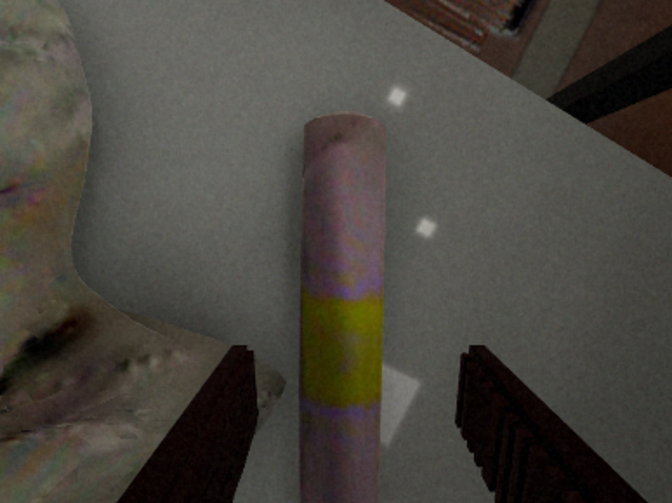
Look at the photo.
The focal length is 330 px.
How far ahead along the tool axis is the pink roll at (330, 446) from the TCP? Answer: about 2.0 cm
Along the approach direction, how far is pixel (146, 330) past the fingertips? Answer: about 3.4 cm
How far ahead of the fingertips, along the gripper's axis, is pixel (268, 396)? Answer: about 2.2 cm
